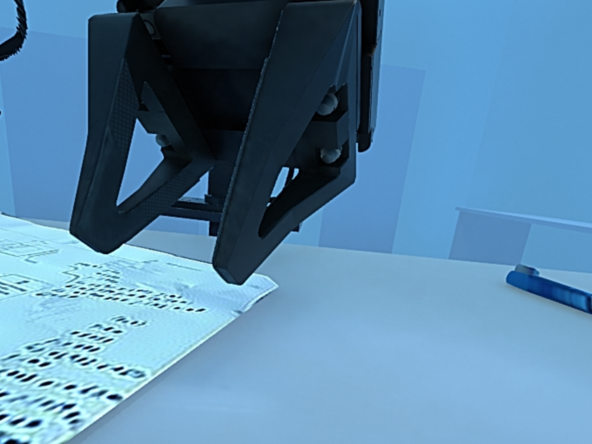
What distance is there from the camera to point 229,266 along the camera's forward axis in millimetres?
80

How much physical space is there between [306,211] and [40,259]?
164 mm

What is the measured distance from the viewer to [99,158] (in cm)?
10.0

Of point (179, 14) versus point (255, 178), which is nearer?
point (255, 178)

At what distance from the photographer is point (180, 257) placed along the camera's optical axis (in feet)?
0.680

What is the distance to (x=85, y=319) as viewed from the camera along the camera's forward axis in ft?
0.365

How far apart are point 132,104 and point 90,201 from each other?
37 mm

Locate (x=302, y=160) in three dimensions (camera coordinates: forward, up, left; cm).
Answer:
(12.5, 2.3, -0.2)

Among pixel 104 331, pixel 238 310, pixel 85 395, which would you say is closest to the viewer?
pixel 85 395

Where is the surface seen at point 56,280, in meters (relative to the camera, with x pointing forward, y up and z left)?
(0.144, -0.030, 0.117)

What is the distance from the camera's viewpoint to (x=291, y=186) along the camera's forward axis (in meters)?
0.120

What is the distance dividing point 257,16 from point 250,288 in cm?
11.7

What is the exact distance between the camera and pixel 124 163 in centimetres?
10.8

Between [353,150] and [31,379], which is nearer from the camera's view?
[31,379]

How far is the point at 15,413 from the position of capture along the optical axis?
0.065 m

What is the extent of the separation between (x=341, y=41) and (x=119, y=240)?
9.6 centimetres

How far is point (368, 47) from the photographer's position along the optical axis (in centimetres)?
11.0
